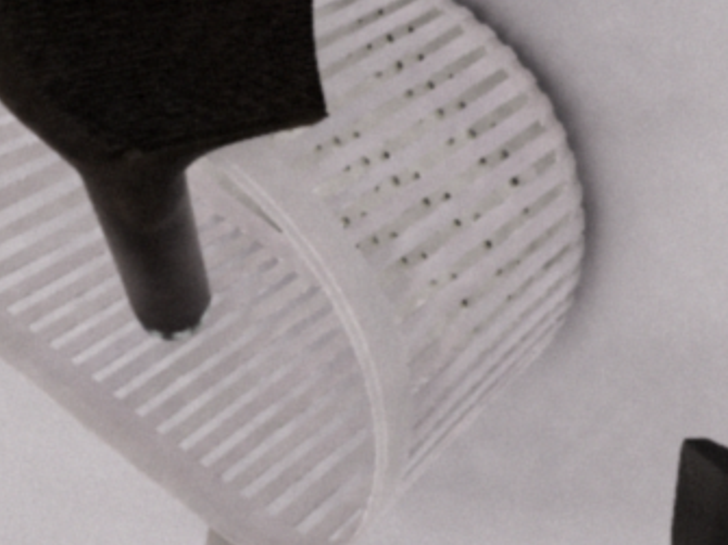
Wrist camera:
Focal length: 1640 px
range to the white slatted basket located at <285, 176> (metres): 0.303
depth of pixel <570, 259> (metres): 0.367
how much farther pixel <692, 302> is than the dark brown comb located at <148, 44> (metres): 0.126
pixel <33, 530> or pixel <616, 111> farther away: pixel <33, 530>
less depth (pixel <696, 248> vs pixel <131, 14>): pixel <131, 14>
